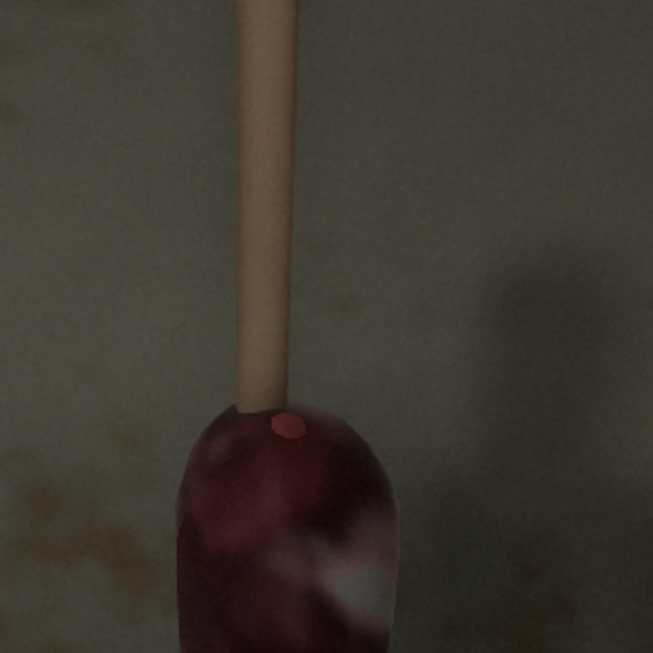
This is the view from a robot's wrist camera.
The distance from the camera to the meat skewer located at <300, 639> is 7.4 centimetres.
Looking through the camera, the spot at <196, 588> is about 7.7 centimetres away.
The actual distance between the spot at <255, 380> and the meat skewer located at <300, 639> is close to 2.0 centimetres.
